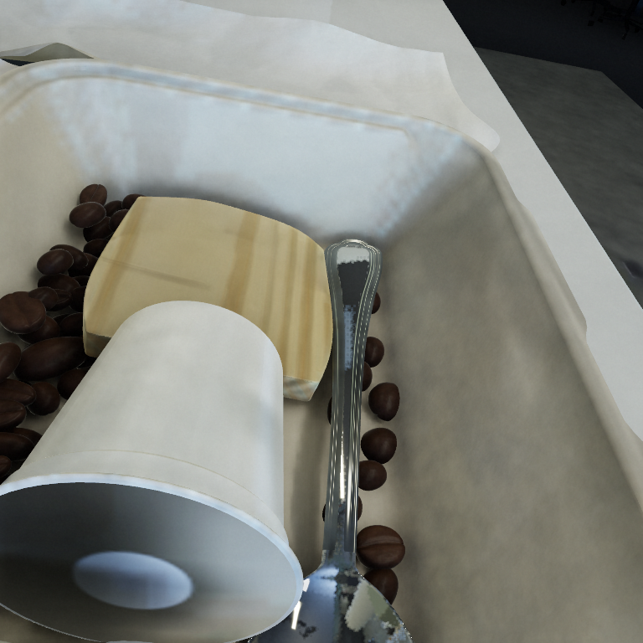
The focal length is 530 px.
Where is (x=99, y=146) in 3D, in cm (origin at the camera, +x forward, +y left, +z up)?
(17.6, 7.4, 5.9)

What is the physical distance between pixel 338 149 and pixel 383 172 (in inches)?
0.70

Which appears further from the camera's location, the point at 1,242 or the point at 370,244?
the point at 370,244

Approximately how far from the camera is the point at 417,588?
4.19 inches

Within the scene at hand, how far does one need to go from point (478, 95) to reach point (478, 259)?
24.5 centimetres

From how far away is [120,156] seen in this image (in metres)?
0.180

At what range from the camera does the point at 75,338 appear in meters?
0.132

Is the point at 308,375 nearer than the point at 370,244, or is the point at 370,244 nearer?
the point at 308,375

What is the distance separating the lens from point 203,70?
29.3cm

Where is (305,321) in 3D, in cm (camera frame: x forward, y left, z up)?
(14.5, 0.4, 0.0)

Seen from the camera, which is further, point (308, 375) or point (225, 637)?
point (308, 375)

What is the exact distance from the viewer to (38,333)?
13.1 centimetres

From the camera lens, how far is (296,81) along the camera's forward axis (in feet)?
0.996

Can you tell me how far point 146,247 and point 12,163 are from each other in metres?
0.042

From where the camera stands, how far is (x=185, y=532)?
69 millimetres

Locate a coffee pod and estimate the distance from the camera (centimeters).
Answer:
(121, 477), 6.3 centimeters

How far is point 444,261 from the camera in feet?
0.520
